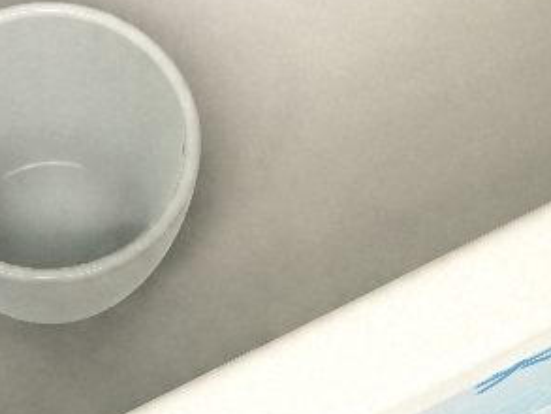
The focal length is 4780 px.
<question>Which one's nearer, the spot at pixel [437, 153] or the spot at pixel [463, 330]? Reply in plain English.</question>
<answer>It looks like the spot at pixel [463, 330] is nearer.</answer>
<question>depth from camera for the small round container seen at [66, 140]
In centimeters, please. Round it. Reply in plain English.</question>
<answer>Roughly 72 cm.</answer>
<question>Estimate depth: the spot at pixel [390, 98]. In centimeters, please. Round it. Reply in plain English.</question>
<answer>The depth is 73 cm.</answer>
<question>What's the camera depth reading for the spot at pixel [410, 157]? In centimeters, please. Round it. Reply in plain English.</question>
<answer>It's about 73 cm away.</answer>
